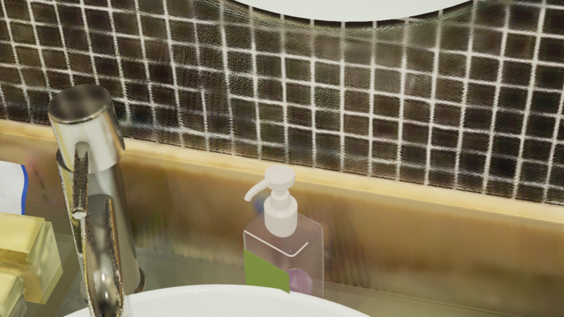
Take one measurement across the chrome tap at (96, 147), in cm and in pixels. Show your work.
Real size ≈ 4.6 cm
Edge pixels: (61, 156), (124, 141)
Apparent size = √((124 − 61)² + (156 − 141)²) = 65 px
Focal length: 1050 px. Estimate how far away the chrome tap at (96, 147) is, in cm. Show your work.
Depth = focal length × real size / apparent size = 1050 × 4.6 / 65 = 74.3 cm
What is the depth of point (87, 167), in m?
0.72
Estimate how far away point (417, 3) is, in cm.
69.0
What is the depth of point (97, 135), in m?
0.73
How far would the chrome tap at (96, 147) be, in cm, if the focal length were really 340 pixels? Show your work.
Depth = focal length × real size / apparent size = 340 × 4.6 / 65 = 24.1 cm
